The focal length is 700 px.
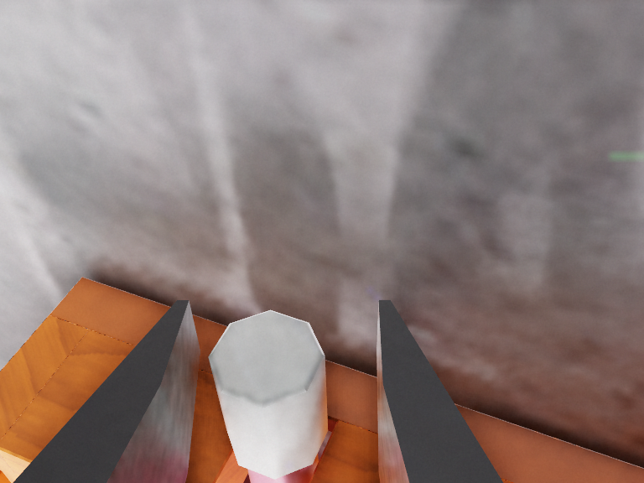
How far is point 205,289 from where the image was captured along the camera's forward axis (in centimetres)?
11.4

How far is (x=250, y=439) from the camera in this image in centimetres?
8.8

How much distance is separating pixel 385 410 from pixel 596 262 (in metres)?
0.028

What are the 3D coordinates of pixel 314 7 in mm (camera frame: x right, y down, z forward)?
(-1, -23, 69)

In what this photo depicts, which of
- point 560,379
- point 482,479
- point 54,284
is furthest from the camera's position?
point 54,284

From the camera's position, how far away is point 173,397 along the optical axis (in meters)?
0.082

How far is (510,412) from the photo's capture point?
103mm

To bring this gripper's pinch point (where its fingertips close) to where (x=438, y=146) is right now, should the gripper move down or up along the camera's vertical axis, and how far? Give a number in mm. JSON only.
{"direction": "up", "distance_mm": 23}

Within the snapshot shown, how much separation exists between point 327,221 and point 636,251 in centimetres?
3.7

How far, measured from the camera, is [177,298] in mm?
119

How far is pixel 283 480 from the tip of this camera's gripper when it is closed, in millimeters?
21

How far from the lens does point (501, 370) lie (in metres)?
0.097

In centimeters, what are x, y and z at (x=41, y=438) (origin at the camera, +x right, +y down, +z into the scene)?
(-4.0, 2.8, 10.4)

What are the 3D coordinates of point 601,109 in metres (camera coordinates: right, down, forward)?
(0.026, -0.012, 0.064)

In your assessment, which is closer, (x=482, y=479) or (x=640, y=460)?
(x=482, y=479)

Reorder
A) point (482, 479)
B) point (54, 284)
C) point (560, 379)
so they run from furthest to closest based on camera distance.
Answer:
point (54, 284)
point (560, 379)
point (482, 479)

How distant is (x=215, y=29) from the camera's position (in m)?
0.076

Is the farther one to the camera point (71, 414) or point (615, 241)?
point (71, 414)

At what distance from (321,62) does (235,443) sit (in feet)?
0.161

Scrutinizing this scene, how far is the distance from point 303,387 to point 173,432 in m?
0.016

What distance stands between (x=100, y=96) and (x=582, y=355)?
0.229 ft

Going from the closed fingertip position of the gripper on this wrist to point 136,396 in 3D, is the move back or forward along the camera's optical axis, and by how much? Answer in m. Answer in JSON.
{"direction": "back", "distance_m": 0.018}

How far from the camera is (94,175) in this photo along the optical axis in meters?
0.104

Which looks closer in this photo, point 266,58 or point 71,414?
point 266,58

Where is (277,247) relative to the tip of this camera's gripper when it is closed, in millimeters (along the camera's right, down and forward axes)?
(-2, -12, 5)

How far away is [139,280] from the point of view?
0.394 feet

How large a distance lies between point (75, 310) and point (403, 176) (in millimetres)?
67
